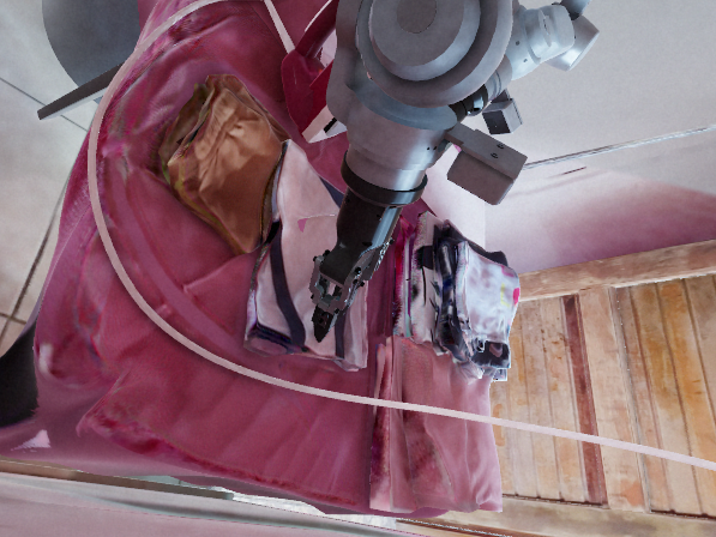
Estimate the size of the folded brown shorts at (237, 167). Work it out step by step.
True size ≈ 12.4 cm
Opposite edges: (178, 112), (272, 199)
Size in pixels = √((272 − 178)² + (199 − 112)²) = 128 px
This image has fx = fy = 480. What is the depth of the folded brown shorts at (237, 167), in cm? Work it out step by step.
Distance = focal length × true size ÷ size in pixels = 480 × 12.4 ÷ 128 = 46.5 cm
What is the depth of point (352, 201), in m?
0.383
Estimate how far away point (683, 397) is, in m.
1.246
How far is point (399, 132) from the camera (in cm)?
32.0
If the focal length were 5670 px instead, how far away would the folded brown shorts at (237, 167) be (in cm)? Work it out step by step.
Distance = focal length × true size ÷ size in pixels = 5670 × 12.4 ÷ 128 = 549.3 cm
